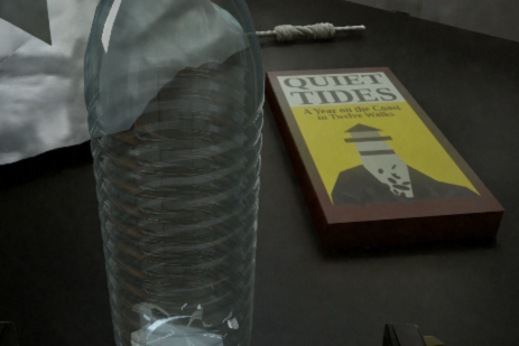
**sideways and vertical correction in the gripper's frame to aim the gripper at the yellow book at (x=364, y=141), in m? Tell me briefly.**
Move the gripper 0.095m to the right and 0.060m down.

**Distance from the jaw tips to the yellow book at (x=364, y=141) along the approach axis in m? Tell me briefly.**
Around 0.234m forward.

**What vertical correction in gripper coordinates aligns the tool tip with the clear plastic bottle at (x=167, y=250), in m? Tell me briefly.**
Go 0.014m down.

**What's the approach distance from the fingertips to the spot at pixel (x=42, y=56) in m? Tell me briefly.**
Roughly 0.320m.

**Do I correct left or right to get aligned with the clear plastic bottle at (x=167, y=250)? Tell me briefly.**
Left for the clear plastic bottle at (x=167, y=250).

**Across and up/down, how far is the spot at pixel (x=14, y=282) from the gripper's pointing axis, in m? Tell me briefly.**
Go 0.104m to the left and 0.091m down.

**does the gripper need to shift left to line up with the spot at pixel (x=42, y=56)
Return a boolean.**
True

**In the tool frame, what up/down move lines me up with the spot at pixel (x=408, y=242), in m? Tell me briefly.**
Shift 0.089m down.

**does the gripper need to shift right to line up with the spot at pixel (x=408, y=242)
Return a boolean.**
True

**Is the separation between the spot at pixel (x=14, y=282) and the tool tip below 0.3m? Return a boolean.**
True

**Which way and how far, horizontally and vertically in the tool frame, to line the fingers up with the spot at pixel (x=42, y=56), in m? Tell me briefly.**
Move the gripper 0.138m to the left and 0.028m down.

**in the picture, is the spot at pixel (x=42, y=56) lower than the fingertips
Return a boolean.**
False.

